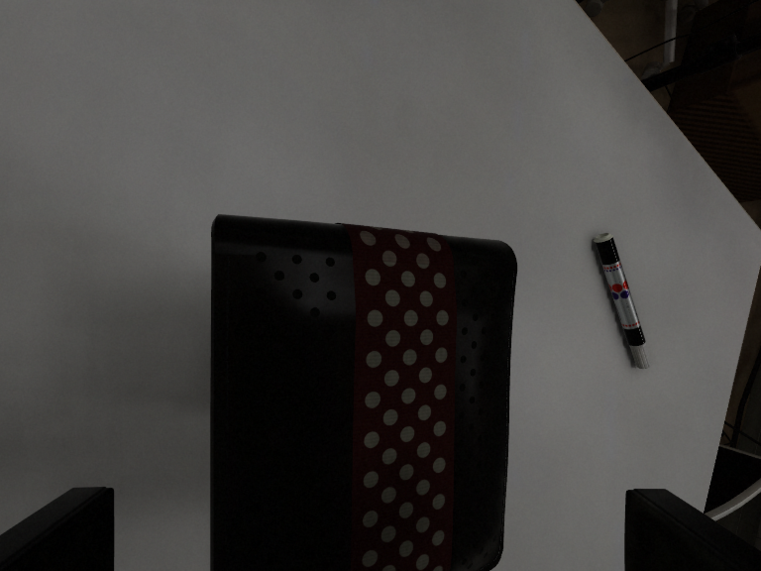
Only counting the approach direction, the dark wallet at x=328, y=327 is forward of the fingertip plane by 0.9 cm.
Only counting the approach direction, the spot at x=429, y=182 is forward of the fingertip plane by 20.5 cm.
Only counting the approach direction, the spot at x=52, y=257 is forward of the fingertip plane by 10.8 cm.
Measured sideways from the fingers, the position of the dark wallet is 1.0 cm left.
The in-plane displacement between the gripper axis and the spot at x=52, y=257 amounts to 15.5 cm left and 5.9 cm up.
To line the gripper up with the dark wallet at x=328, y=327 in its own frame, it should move 1.0 cm left and 3.5 cm up.
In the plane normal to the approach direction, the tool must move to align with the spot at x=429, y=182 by 4.2 cm right and 12.2 cm up.
